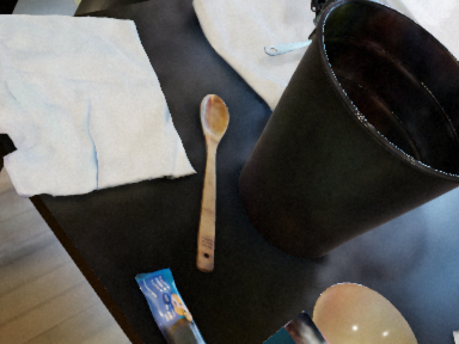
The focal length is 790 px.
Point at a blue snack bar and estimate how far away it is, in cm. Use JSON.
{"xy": [160, 305], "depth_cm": 88.5}
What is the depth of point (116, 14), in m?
1.158
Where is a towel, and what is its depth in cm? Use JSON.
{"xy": [26, 65], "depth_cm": 95.6}
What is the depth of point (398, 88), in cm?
108.1
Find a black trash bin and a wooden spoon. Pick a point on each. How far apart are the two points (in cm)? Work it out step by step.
Black trash bin: pixel (385, 111), depth ≈ 109.9 cm
Wooden spoon: pixel (216, 111), depth ≈ 114.2 cm
Offset in the image plane ≈ 23.6 cm
Depth offset = 114.2 - 109.9 = 4.3 cm
Straight-line distance = √(offset in the image plane² + depth offset²) = √(23.6² + 4.3²) = 24.0 cm
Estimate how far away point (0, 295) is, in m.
1.645
